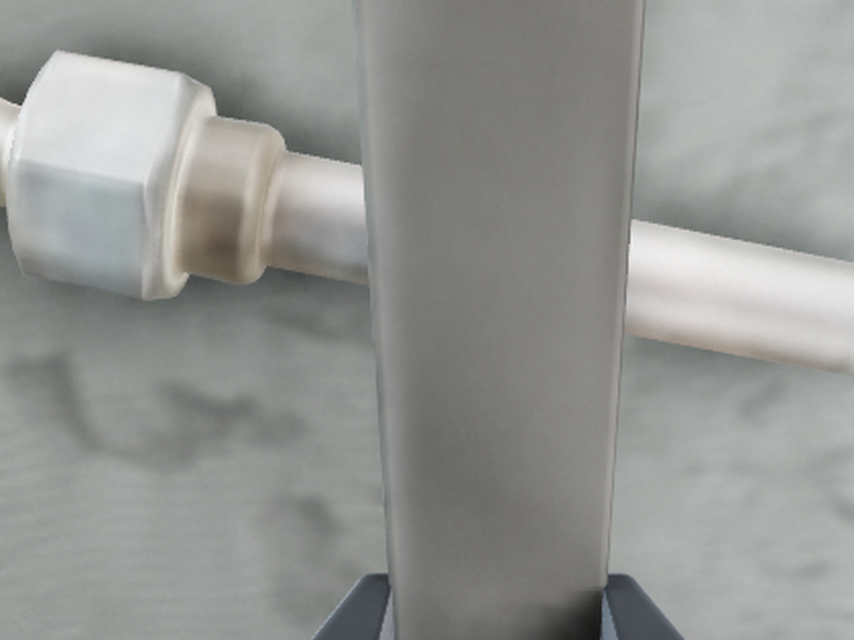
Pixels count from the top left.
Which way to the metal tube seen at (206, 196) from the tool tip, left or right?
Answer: left
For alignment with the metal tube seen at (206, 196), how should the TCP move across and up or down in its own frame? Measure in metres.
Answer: left: 0.031, up: 0.033
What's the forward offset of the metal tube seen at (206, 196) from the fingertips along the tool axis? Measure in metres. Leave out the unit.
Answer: 0.028
